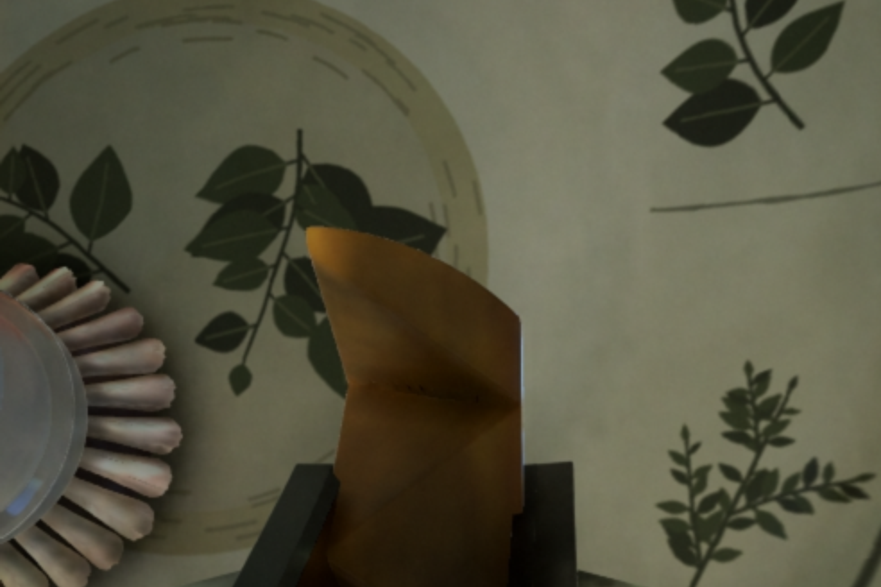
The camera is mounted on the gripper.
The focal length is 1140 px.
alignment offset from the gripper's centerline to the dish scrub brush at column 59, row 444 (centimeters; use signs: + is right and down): -7.5, 1.4
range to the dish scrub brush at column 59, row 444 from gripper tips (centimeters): 9.5
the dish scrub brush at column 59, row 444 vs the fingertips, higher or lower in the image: higher
